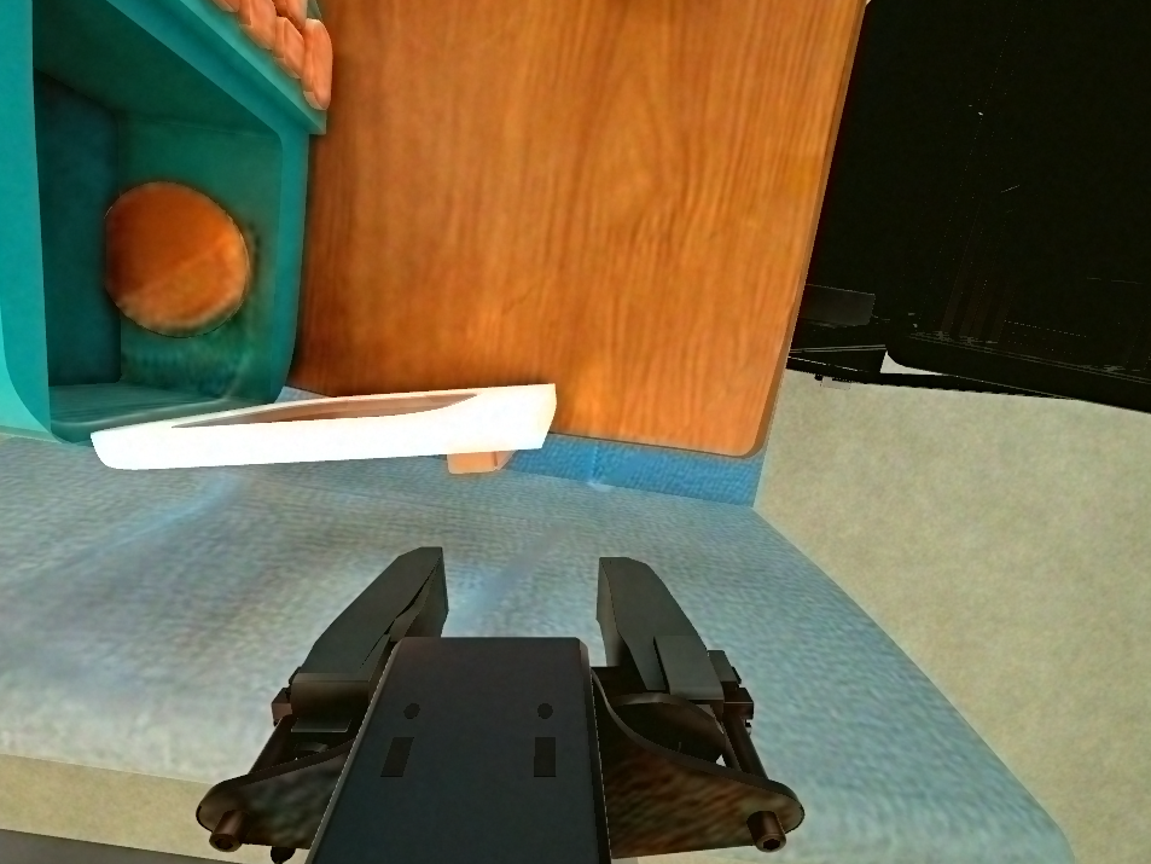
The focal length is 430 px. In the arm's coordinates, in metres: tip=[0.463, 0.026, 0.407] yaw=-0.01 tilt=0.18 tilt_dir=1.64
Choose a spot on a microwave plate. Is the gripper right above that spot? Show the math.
Microwave plate: pixel (190, 260)
Going straight down, the gripper lands at: (544, 422)
Gap right in the picture ≈ -0.190 m
Gap up in the picture ≈ 0.122 m
Picture right, in the arm's axes = (cos(yaw), sin(yaw)) = (cos(-0.01), sin(-0.01)) = (1.000, -0.010)
Picture up, in the arm's axes = (-sin(yaw), cos(yaw)) = (0.010, 1.000)
Move = gap right · picture right + gap up · picture up = -0.190 · (1.000, -0.010) + 0.122 · (0.010, 1.000) = (-0.189, 0.124) m
Goal = tip + move = (0.463, 0.026) + (-0.189, 0.124) = (0.274, 0.150) m
Distance to move = √((-0.189)² + 0.124²) = 0.226 m
Lined up (within 0.02 m)? 0.226 ≥ 0.02, so no
